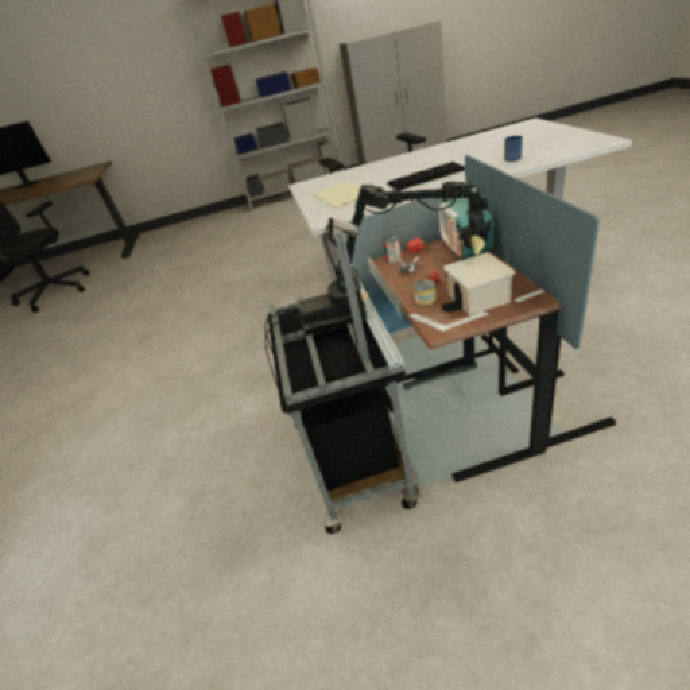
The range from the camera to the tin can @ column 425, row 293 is 4.4 ft.
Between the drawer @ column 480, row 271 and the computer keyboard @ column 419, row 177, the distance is 3.3 ft.
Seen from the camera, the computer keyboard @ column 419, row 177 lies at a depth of 6.8 ft.
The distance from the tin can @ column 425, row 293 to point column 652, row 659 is 3.6 ft.
